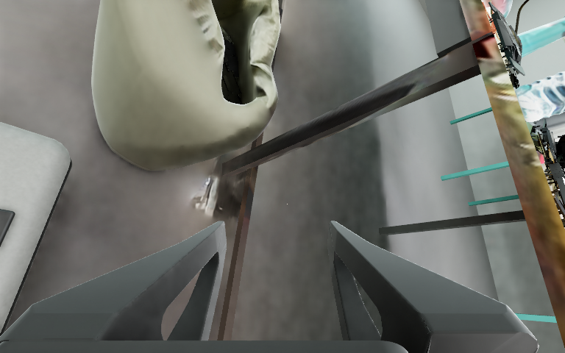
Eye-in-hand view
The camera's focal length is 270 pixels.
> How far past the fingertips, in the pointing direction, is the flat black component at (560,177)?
About 14.5 centimeters
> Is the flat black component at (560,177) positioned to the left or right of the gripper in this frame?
Right
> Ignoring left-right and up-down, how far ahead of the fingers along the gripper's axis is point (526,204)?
About 13.5 centimeters
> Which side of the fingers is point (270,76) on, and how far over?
Left by 2.1 centimeters
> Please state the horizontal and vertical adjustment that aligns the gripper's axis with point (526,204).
Right by 25.4 centimeters; down by 6.6 centimeters
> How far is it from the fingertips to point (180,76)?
About 33.1 centimeters
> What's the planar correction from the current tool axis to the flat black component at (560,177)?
Right by 28.7 centimeters; down by 3.9 centimeters
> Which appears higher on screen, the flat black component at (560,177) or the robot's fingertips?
The flat black component at (560,177)
